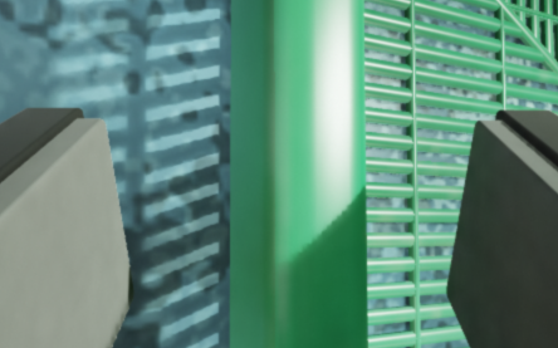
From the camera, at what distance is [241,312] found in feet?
0.208

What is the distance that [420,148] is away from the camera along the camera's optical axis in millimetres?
139

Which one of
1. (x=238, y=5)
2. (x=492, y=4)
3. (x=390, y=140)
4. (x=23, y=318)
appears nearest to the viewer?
(x=23, y=318)

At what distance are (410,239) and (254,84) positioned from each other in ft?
0.286

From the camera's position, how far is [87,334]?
0.182 feet

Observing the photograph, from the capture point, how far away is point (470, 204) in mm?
62

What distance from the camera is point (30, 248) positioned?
0.143 feet

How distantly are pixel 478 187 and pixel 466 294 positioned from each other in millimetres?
14

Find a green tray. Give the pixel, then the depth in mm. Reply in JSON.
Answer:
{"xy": [292, 310], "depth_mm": 56}

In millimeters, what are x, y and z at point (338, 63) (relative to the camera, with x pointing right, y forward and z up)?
(7, 61, 13)

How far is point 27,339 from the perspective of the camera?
1.68 inches

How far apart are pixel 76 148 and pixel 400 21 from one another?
4.31 inches

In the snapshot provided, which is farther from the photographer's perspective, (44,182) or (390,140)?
(390,140)

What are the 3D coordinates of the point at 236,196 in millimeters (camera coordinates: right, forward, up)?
(-5, 66, -3)

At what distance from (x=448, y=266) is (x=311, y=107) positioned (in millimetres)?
98

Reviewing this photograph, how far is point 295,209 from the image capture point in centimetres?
5.7

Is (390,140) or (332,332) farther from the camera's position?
(390,140)

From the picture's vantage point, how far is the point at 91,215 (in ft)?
0.186
